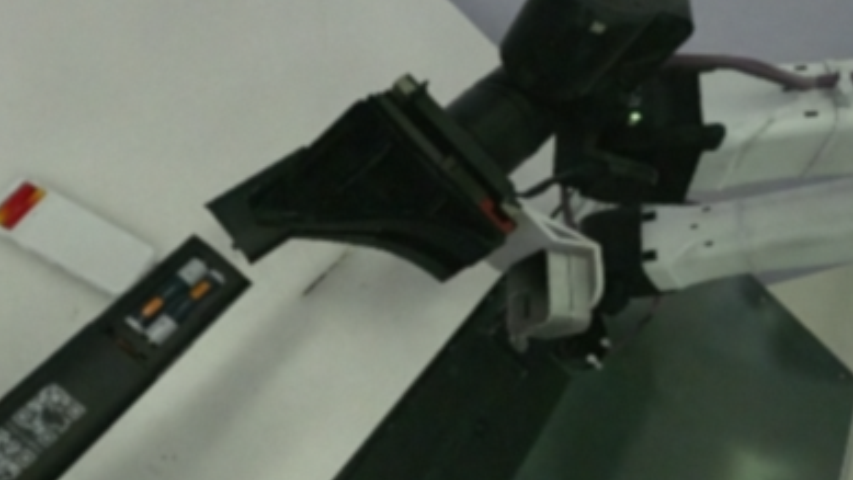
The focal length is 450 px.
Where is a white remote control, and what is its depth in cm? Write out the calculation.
Position in the image: (126, 255)
Opposite edges: (54, 262), (84, 208)
Span in pixels = √((84 − 54)² + (262 − 208)²) = 62 px
Actual span ≈ 5.4 cm
Distance from the camera = focal length × actual span / span in pixels = 450 × 5.4 / 62 = 39.2 cm
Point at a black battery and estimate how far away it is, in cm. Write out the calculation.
Position in the image: (169, 318)
Opposite edges: (149, 340), (219, 274)
Span in pixels = √((219 − 149)² + (340 − 274)²) = 96 px
Actual span ≈ 4.3 cm
Distance from the camera = focal length × actual span / span in pixels = 450 × 4.3 / 96 = 20.2 cm
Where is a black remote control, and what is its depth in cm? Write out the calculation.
Position in the image: (58, 426)
Opposite edges: (40, 364), (103, 435)
Span in pixels = √((103 − 40)² + (435 − 364)²) = 95 px
Actual span ≈ 4.0 cm
Distance from the camera = focal length × actual span / span in pixels = 450 × 4.0 / 95 = 18.9 cm
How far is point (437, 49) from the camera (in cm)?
61.7
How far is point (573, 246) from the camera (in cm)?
22.8
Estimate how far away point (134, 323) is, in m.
0.203
